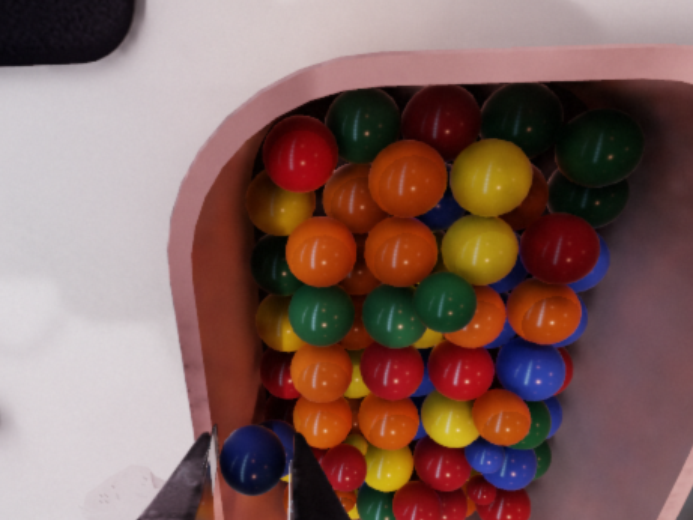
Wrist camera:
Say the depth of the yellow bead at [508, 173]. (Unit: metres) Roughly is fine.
Approx. 0.12 metres
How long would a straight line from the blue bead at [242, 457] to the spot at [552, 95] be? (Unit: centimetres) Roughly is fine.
Approx. 10 centimetres
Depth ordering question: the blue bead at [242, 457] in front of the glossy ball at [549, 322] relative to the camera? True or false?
True
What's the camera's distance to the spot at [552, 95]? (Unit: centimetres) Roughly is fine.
Approx. 12 centimetres
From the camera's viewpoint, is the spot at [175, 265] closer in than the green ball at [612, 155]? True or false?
True
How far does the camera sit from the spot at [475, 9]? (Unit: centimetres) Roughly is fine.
Approx. 13 centimetres
